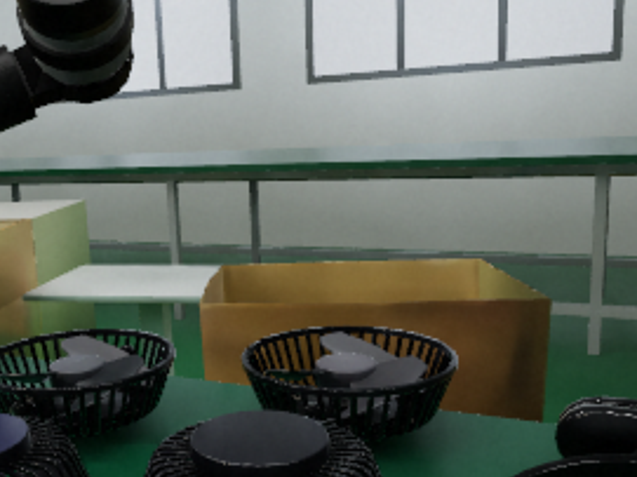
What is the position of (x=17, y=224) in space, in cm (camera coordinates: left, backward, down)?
(90.5, -223.8, -4.3)

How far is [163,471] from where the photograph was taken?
0.389m

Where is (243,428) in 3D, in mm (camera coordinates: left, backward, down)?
(42, -421, 104)

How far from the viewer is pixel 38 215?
95.94 inches

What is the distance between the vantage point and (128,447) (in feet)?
1.686

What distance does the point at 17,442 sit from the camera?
39.9 cm

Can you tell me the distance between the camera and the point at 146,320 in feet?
7.805

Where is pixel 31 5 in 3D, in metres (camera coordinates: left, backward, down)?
(0.238, -0.625, -0.193)

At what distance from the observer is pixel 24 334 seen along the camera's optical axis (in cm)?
226.0

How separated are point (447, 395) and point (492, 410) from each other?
0.069 m

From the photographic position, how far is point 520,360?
48.80 inches

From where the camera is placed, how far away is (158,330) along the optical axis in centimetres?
237.9

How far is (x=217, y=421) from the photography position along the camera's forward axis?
0.431 m
